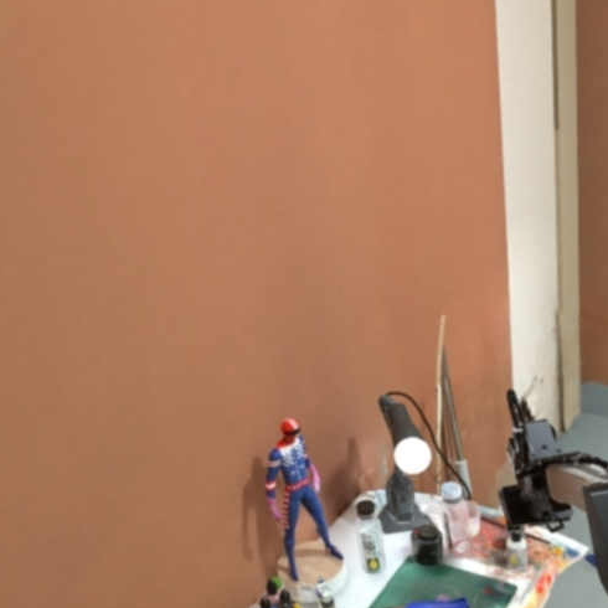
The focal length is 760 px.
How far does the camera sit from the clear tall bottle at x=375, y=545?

143 centimeters.

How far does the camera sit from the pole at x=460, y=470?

200 centimeters.

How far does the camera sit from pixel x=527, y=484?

110 centimeters.

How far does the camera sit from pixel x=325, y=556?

147 centimeters.

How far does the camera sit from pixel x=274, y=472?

134 centimeters.

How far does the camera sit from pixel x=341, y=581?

143 centimeters.

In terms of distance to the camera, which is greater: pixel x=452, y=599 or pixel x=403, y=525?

Pixel x=403, y=525.

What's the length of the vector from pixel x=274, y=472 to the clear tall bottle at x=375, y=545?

26 centimeters.

